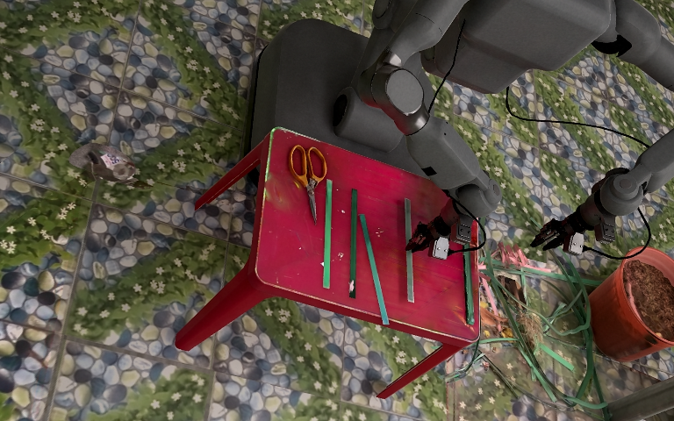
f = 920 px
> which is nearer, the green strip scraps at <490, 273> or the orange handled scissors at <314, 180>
The orange handled scissors
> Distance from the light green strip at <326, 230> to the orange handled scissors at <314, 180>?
Roughly 0.13 m
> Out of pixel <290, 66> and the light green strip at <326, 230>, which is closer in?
The light green strip at <326, 230>
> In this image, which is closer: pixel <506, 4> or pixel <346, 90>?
Pixel <506, 4>
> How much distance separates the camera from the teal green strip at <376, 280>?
Roughly 2.26 m
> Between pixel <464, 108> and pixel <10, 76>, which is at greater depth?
Pixel <464, 108>
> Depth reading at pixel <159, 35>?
Roughly 2.91 m
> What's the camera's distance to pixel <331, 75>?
Roughly 2.81 m
